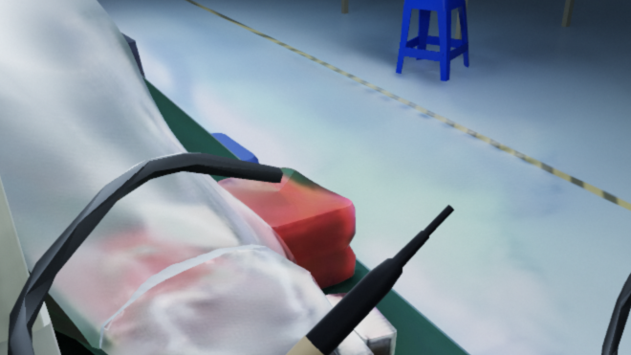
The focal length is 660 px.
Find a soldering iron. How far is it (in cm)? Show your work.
Position in the image: (352, 317)
Edge pixels: (353, 288), (373, 308)
Size in the image = sqrt((373 - 353)^2 + (308 - 288)^2) = 28 px
Actual size ≈ 1.5 cm
Depth = focal length * actual size / size in the image = 660 * 1.5 / 28 = 35.4 cm
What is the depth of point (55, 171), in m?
0.59
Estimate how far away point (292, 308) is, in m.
0.47
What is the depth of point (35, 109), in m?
0.72
